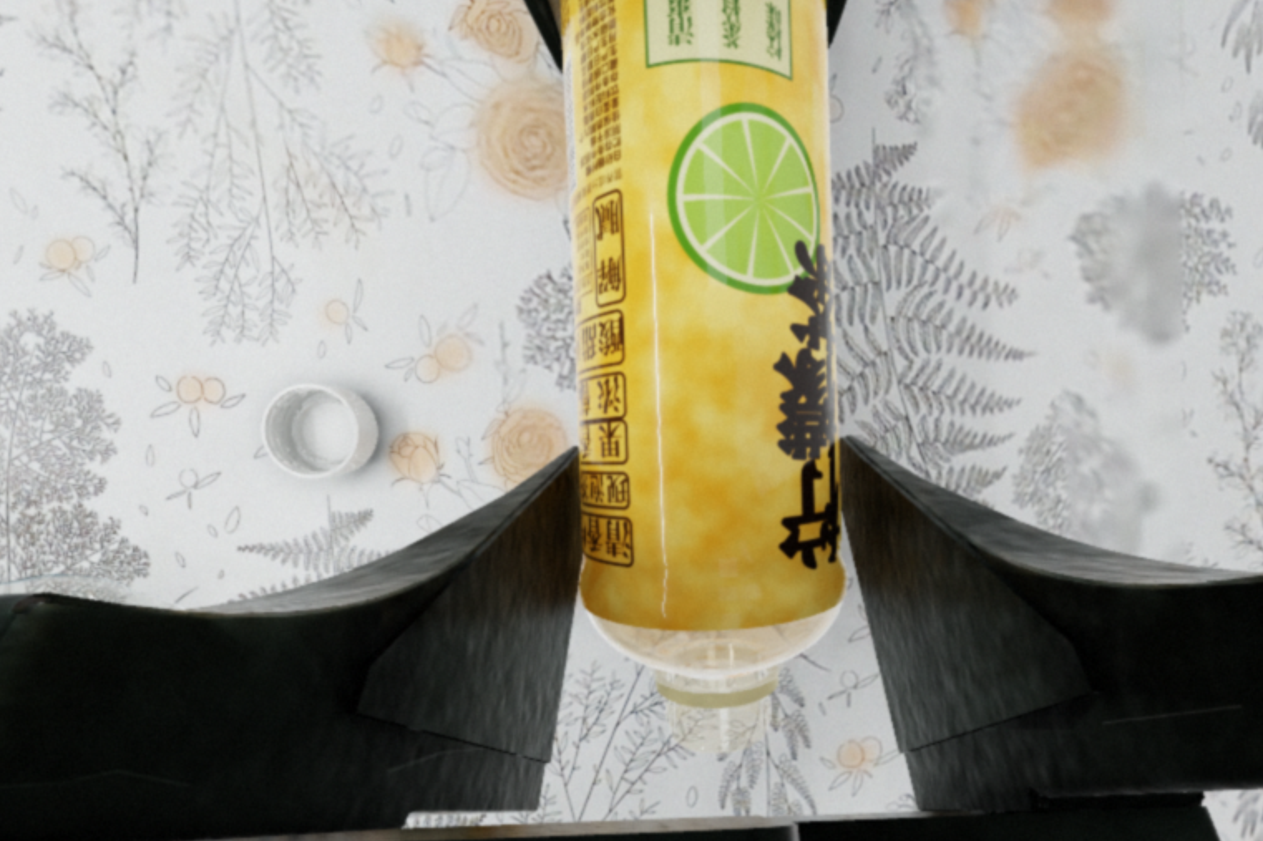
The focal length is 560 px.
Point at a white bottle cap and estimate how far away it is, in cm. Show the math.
Location: (341, 418)
Edge pixels: (311, 479), (326, 386)
Apparent size = sqrt((326 - 311)^2 + (479 - 386)^2) = 94 px
Physical size ≈ 3.2 cm
Depth = focal length * physical size / apparent size = 560 * 3.2 / 94 = 19.1 cm
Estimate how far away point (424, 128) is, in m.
0.20
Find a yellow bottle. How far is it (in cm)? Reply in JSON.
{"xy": [755, 432], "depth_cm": 10.8}
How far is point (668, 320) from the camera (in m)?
0.11
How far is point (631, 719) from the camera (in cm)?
21.5
